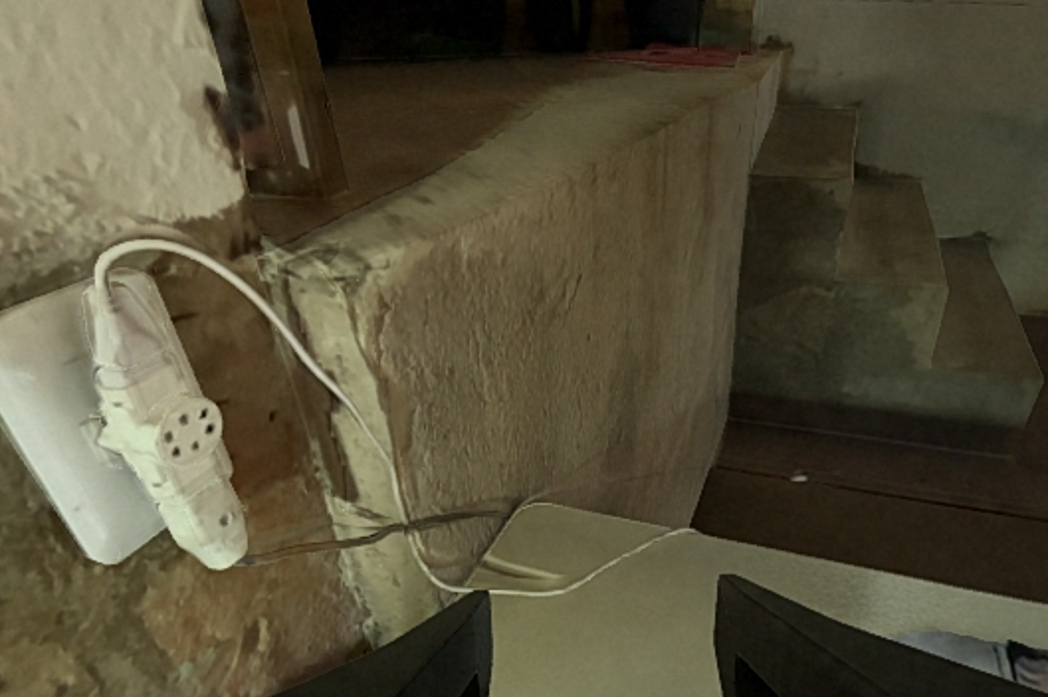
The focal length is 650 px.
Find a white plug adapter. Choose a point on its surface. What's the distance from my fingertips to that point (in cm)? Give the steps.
Where the fingertips would meet: pixel (603, 614), depth ≈ 11.3 cm
White plug adapter: pixel (153, 379), depth ≈ 27.6 cm
Forward = object depth − fingertip depth = 27.6 − 11.3 = 16.3 cm
Right of the fingertips ≈ -18.6 cm
Down from the fingertips ≈ -5.5 cm
Distance = √(forward² + right² + down²) = √(16.3² + (-18.6)² + (-5.5)²) = 25.3 cm
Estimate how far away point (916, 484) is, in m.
1.833
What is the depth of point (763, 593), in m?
0.093
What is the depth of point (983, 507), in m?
1.738
